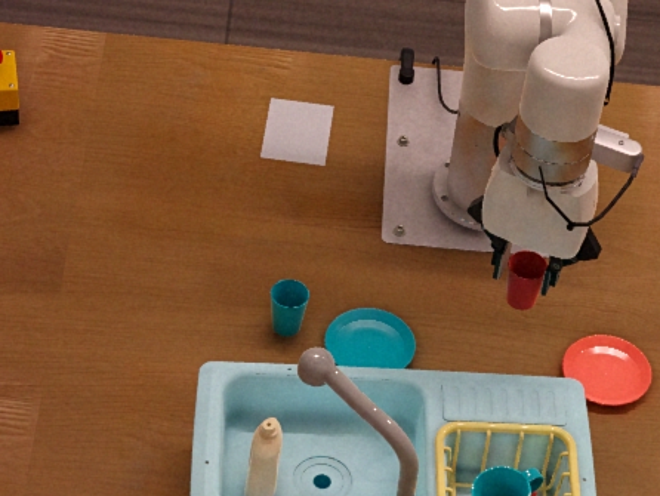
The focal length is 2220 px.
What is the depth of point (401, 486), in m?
2.054
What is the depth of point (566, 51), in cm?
207.8
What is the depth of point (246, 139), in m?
2.613
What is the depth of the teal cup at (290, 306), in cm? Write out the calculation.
Real size ≈ 6.1 cm
Edge pixels: (290, 280), (290, 336)
Apparent size = 336 − 280 = 56 px
Distance = focal length × real size / apparent size = 2220 × 6.1 / 56 = 241.8 cm
